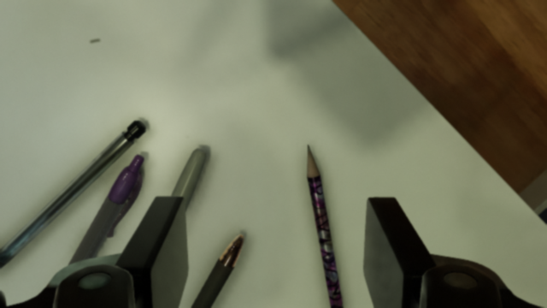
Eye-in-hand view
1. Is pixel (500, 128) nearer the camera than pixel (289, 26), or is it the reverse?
Pixel (289, 26).
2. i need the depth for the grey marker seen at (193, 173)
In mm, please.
290 mm.
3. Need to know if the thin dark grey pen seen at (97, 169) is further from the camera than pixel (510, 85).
No.
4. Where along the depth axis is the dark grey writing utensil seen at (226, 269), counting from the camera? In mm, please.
305 mm.
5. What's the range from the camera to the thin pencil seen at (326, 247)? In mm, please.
306 mm.
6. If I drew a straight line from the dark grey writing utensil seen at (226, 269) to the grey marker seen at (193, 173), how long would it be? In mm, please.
61 mm.
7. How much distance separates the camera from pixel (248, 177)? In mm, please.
303 mm.
